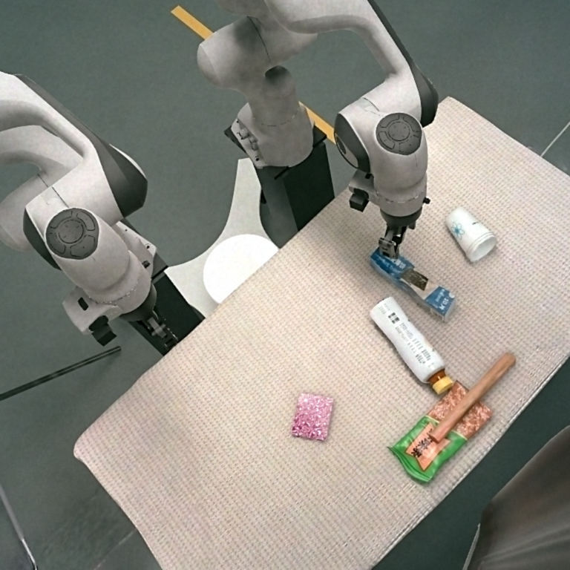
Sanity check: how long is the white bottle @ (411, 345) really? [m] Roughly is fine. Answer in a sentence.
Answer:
Based on the photo, the length of the white bottle @ (411, 345) is estimated at 0.2 m.
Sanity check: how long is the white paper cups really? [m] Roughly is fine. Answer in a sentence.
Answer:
Based on the photo, the length of the white paper cups is estimated at 0.1 m.
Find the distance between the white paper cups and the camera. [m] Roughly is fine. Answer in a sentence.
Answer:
In this image, the depth of the white paper cups is roughly 1.4 m.
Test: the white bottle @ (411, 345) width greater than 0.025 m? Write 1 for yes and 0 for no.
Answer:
1
